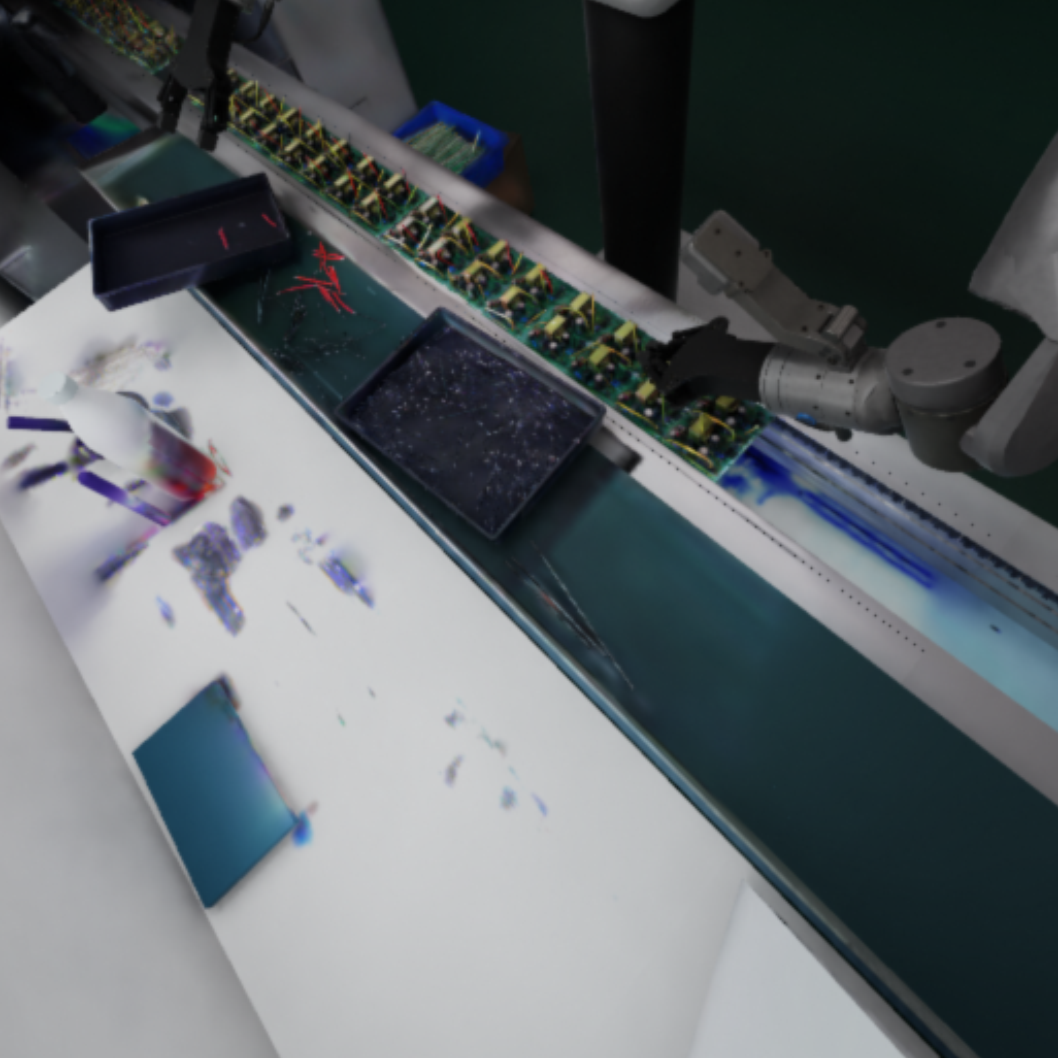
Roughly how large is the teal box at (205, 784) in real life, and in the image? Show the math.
Real span ≈ 16.9 cm
Edges: (168, 720), (253, 866)
Span in pixels = √((253 − 168)² + (866 − 720)²) = 169 px
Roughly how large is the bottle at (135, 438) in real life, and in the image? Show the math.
Real span ≈ 21.5 cm
Edges: (40, 381), (212, 484)
Span in pixels = √((212 − 40)² + (484 − 381)²) = 200 px
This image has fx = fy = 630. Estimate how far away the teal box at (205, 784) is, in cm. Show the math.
Depth = focal length × real span / span in pixels = 630 × 16.9 / 169 = 63.0 cm
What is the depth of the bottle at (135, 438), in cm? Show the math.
Depth = focal length × real span / span in pixels = 630 × 21.5 / 200 = 67.7 cm
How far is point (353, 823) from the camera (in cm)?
58.0
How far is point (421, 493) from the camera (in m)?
0.633
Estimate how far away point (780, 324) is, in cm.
42.2
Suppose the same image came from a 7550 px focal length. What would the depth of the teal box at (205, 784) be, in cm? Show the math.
Depth = focal length × real span / span in pixels = 7550 × 16.9 / 169 = 755.0 cm
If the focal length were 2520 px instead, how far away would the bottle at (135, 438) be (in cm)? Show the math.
Depth = focal length × real span / span in pixels = 2520 × 21.5 / 200 = 270.9 cm
